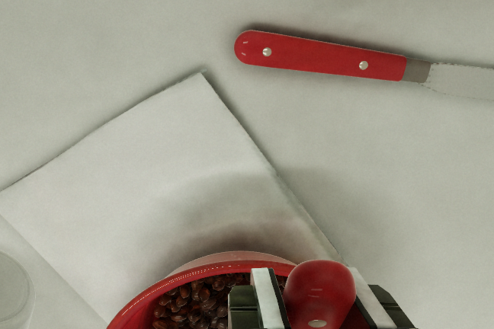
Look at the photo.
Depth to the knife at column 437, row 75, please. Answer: 29 cm
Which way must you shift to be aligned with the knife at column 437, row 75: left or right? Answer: right
